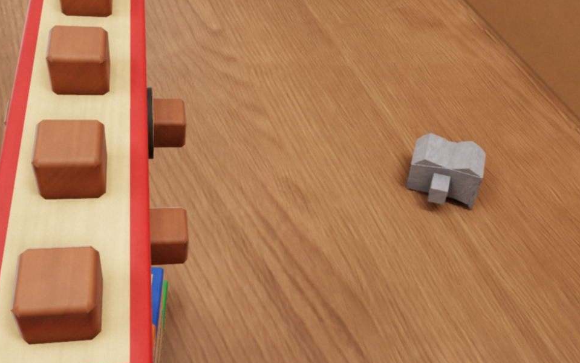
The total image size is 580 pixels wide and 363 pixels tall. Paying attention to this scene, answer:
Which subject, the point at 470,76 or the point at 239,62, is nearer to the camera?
the point at 239,62

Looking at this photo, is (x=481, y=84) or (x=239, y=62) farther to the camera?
(x=481, y=84)

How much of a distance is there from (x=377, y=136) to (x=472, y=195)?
0.082 meters

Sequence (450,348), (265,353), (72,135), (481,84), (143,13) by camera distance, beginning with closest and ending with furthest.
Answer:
(72,135), (143,13), (265,353), (450,348), (481,84)

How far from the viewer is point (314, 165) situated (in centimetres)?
40.7

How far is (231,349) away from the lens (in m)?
0.312

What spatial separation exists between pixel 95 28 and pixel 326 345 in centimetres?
22.9

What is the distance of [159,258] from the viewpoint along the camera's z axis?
175 mm

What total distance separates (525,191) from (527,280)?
78mm

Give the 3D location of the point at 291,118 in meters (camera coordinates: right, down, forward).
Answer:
(0.001, -0.046, 0.434)

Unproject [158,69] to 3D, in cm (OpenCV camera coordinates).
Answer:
(-9.9, -8.4, 44.4)

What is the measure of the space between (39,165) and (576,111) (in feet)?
1.550

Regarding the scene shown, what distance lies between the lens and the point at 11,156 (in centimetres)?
12.8

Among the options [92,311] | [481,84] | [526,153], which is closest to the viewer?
[92,311]

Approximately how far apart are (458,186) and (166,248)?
265mm

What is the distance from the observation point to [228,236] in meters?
0.358

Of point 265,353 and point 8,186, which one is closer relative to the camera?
point 8,186

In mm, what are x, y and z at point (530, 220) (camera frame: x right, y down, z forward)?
(165, 27, 408)

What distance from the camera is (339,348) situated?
32.3 centimetres

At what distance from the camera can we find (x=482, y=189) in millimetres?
420

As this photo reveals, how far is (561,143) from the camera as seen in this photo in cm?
46.7

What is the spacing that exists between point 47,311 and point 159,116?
0.372 feet

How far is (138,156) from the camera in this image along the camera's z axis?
5.27 inches
